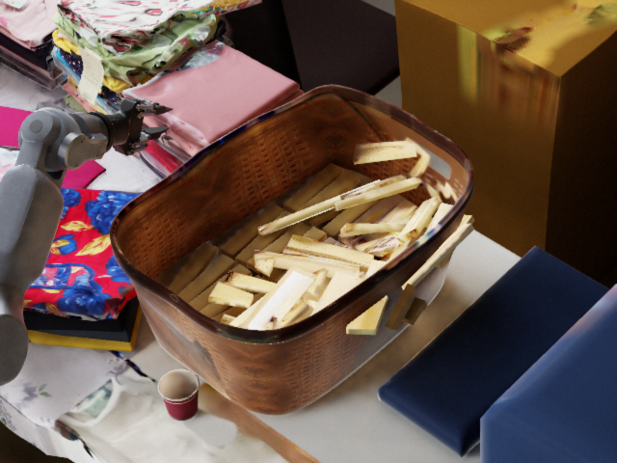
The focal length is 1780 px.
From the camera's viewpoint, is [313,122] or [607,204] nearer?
[313,122]

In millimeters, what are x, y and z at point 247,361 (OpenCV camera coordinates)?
(-91, 194, 2655)

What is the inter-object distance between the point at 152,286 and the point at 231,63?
1.876 feet

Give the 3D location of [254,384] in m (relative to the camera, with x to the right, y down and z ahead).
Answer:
(-0.081, 0.233, 2.705)

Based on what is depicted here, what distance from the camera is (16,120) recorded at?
3.336 m

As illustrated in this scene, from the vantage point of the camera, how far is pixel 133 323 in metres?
2.907

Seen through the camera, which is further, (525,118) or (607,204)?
(607,204)

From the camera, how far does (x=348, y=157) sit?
3.050 metres

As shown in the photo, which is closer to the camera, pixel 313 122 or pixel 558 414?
pixel 558 414

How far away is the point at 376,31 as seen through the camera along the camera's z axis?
12.587ft

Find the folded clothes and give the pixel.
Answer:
(199,31)

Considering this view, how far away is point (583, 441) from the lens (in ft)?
7.942

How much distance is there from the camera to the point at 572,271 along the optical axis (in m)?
2.904

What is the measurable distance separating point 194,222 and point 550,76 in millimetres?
807

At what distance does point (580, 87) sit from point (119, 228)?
104.5cm

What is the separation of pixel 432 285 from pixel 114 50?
2.331 feet

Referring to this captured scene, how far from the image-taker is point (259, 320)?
2700mm

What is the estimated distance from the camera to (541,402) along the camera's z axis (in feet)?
8.105
